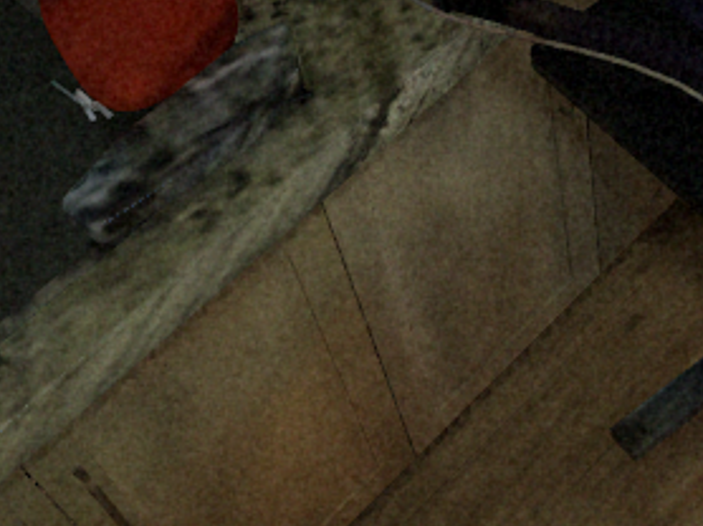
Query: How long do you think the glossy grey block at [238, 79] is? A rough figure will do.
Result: 1 foot, roughly.
